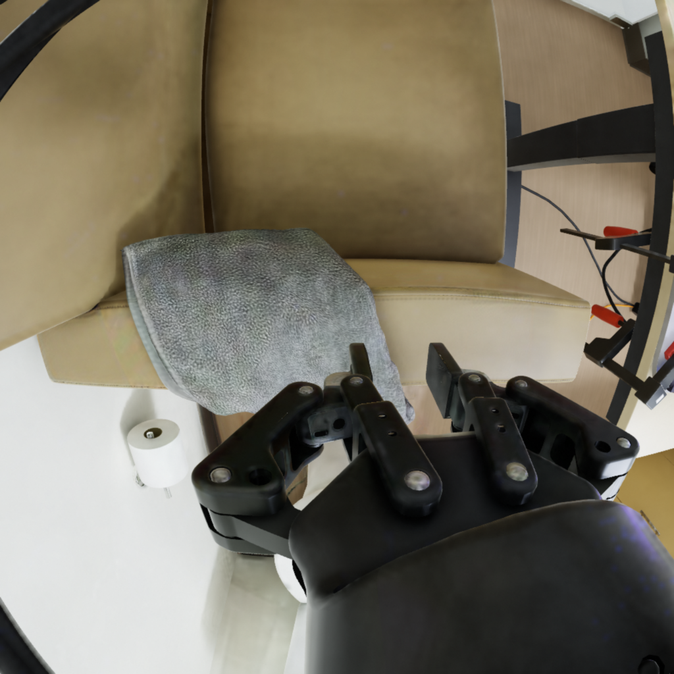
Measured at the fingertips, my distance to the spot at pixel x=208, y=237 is 26.0 centimeters.
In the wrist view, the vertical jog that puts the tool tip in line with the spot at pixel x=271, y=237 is 4.3 centimeters up.
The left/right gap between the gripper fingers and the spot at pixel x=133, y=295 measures 24.0 centimeters to the left.
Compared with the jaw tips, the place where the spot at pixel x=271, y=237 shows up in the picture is higher.
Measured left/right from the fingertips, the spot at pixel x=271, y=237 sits 9.4 centimeters to the left.
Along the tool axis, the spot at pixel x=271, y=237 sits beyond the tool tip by 20.7 centimeters.
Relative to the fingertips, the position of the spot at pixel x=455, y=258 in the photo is higher.
